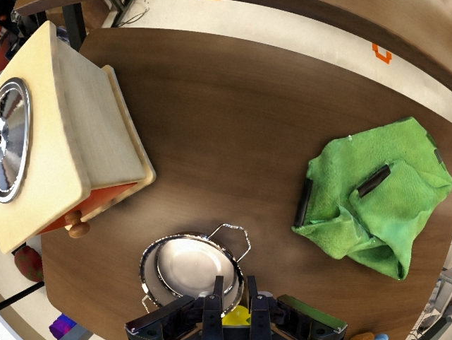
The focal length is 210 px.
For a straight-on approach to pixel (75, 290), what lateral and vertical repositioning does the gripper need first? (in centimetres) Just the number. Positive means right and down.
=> -22.5, 6.8
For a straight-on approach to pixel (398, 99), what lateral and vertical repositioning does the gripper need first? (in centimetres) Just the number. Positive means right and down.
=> 20.9, -19.5
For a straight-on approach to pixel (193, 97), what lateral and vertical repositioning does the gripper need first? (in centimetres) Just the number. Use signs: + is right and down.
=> -4.3, -18.4
